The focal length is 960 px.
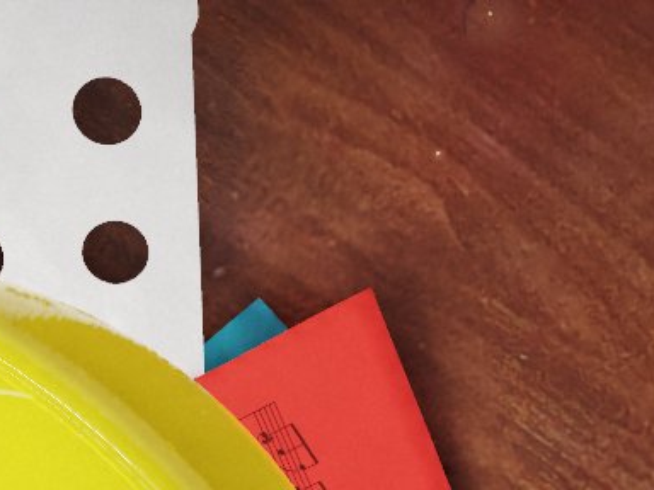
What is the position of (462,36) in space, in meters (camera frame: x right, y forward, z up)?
(0.051, 0.358, 0.078)

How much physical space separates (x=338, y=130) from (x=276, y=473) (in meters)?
0.272

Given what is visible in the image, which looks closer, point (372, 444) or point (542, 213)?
point (372, 444)

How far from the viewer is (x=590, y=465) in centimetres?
35.6

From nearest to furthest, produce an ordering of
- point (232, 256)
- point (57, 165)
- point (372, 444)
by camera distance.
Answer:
point (57, 165) < point (372, 444) < point (232, 256)

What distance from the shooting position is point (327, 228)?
1.150 ft

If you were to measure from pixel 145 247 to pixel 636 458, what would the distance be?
0.197 meters

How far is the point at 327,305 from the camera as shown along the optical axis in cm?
35.0

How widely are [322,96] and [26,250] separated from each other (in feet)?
0.401

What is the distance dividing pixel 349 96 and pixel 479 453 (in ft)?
0.459

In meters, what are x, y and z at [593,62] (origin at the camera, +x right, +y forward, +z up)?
(0.101, 0.362, 0.069)

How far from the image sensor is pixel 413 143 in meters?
0.355

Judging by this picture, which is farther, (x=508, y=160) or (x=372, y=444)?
(x=508, y=160)

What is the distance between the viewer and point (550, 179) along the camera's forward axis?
1.178ft

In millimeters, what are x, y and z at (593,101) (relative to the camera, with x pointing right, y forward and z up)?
(101, 362, 54)

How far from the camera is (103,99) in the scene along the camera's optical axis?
345 millimetres

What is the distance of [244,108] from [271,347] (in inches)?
3.65

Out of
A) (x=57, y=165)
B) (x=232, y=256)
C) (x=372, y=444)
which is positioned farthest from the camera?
(x=232, y=256)

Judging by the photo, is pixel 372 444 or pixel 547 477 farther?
pixel 547 477

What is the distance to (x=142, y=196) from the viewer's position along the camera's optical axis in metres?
0.292

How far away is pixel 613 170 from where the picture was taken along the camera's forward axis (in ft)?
1.186

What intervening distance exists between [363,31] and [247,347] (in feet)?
0.406

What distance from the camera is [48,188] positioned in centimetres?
28.7
